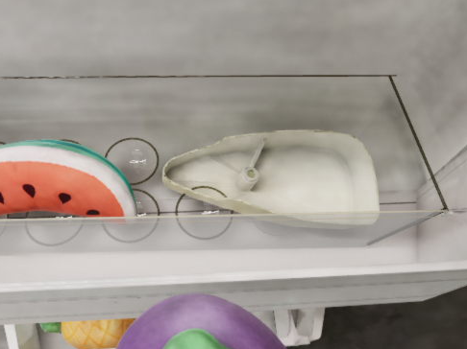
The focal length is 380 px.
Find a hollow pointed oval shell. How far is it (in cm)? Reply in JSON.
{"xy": [327, 165], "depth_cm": 29.3}
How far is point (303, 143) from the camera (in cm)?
29.5
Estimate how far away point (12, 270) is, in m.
0.269
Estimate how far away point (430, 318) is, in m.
1.440
